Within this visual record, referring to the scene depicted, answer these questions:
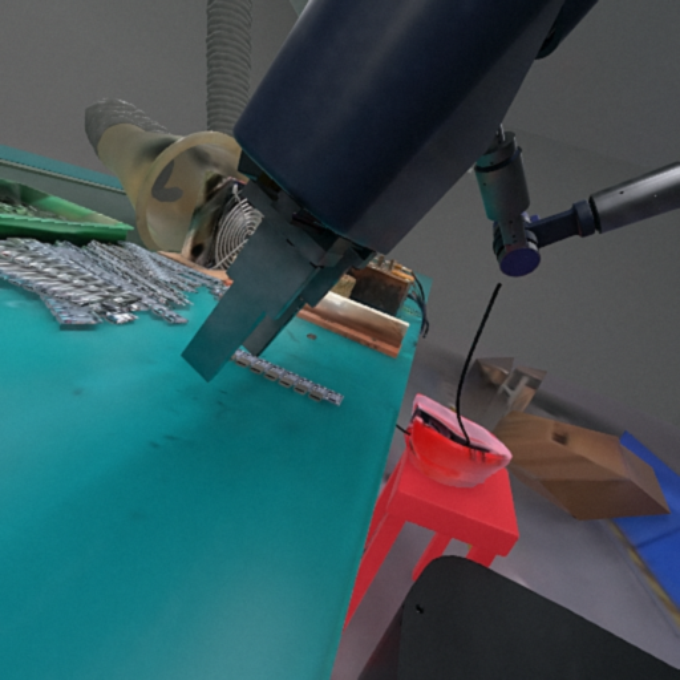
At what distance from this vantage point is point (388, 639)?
1.576ft

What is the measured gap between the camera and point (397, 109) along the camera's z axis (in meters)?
0.080

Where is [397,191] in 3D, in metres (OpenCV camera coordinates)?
(0.019, -0.048, 0.110)

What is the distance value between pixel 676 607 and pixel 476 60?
1.930 m

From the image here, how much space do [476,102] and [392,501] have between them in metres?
0.655

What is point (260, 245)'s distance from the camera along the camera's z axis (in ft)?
0.458

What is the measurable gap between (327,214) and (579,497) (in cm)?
184.4

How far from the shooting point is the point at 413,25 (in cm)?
7.2

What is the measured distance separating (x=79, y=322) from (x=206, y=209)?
0.259 metres

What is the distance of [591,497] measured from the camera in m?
1.477

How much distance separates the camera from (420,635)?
45.0 centimetres

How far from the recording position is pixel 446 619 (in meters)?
0.484

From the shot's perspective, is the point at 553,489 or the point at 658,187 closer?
the point at 658,187

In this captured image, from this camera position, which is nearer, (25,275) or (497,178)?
(25,275)

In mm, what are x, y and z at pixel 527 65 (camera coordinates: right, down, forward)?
(63, -91, 112)

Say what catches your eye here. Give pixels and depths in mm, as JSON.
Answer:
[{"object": "brown box", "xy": [578, 457], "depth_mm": 1565}, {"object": "component strip", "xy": [300, 383], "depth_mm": 229}, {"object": "wooden fixture", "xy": [381, 335], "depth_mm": 388}, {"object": "pink bag", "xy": [441, 469], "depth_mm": 672}]

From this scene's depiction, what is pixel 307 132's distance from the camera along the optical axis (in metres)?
0.081

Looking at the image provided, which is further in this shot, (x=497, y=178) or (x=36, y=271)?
(x=497, y=178)
